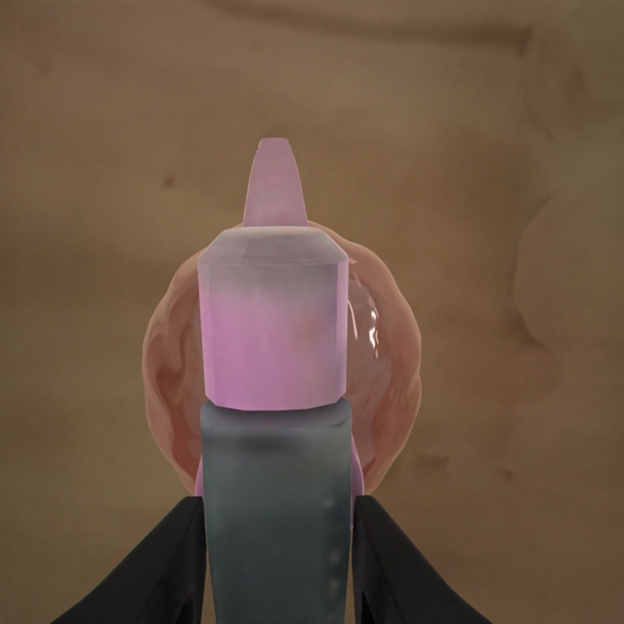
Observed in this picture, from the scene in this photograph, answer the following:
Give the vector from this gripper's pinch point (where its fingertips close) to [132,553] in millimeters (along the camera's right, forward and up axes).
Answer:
(-17, -26, 5)

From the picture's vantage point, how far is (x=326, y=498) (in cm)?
5.9

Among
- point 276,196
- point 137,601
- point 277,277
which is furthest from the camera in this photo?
point 276,196

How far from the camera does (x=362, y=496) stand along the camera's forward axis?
0.103m

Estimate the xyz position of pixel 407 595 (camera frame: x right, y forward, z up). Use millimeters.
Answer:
(11, 72, -32)

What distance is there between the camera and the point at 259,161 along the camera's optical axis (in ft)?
0.357

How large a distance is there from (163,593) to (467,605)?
35 millimetres

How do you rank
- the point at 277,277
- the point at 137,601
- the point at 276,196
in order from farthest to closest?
the point at 276,196 → the point at 137,601 → the point at 277,277

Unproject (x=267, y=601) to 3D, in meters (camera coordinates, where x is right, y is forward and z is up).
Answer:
(-0.005, 0.066, -0.030)

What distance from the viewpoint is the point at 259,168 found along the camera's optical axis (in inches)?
4.21

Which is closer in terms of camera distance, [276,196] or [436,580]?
[436,580]

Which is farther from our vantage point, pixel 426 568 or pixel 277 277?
pixel 426 568

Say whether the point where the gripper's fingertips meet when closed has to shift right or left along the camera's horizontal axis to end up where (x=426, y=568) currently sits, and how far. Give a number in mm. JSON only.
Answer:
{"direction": "right", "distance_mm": 19}

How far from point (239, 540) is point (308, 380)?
0.019 m

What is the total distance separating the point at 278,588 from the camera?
0.213 ft

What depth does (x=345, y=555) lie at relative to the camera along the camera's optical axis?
0.064 meters

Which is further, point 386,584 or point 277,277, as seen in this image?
point 386,584

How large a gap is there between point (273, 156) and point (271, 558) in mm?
69

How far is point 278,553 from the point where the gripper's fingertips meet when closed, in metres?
0.048

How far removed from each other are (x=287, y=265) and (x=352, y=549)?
0.074 metres

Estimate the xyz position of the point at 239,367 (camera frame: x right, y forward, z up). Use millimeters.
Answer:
(-6, 53, -5)

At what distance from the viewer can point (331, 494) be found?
59 mm

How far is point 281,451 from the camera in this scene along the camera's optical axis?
0.186 feet

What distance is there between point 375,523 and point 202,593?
0.108ft

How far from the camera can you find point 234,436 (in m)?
0.056
